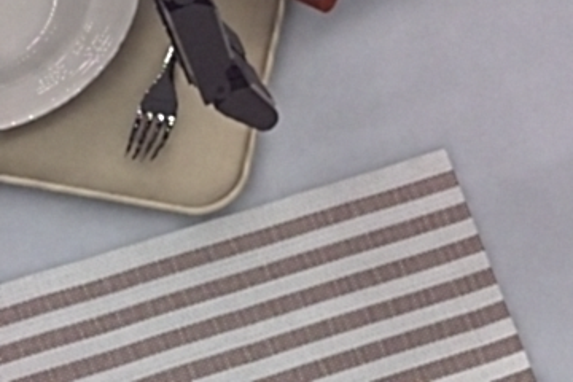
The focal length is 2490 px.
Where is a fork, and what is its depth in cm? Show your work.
Location: (163, 101)
Edge pixels: (141, 98), (177, 110)
Size in pixels = sqrt((177 - 141)^2 + (110 - 98)^2) = 38 px
True size ≈ 2.4 cm
Distance from the camera = focal length * true size / size in pixels = 2490 * 2.4 / 38 = 157.3 cm
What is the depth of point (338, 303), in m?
1.51
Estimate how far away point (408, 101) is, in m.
1.57
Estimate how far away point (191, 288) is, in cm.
150.5
